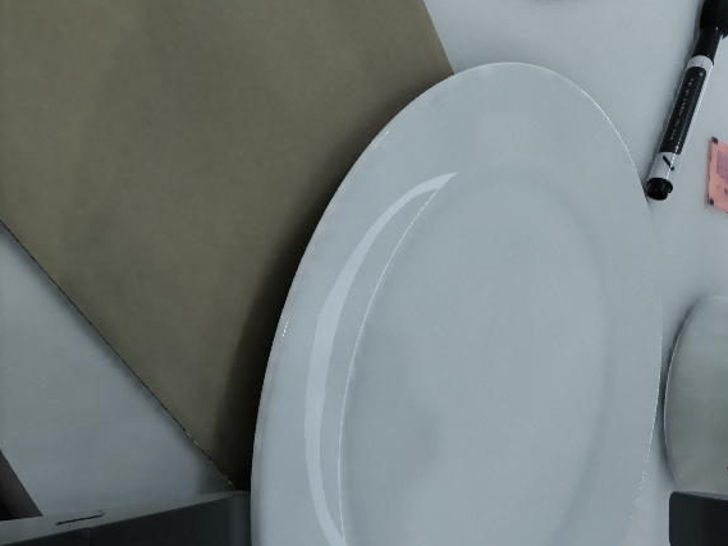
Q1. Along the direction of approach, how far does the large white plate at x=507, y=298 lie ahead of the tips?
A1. 0.068 m.

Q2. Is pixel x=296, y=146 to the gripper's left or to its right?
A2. Left.

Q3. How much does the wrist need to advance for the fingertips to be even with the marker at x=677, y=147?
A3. 0.147 m.

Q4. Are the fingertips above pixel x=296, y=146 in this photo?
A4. No.

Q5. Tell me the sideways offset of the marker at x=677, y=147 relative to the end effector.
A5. Right by 0.102 m.

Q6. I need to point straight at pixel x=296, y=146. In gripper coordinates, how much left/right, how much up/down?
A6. Left by 0.033 m and up by 0.070 m.

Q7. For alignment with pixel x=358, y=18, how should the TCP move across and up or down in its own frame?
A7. Left by 0.021 m and up by 0.100 m.

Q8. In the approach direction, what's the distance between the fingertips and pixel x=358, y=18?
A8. 0.030 m.

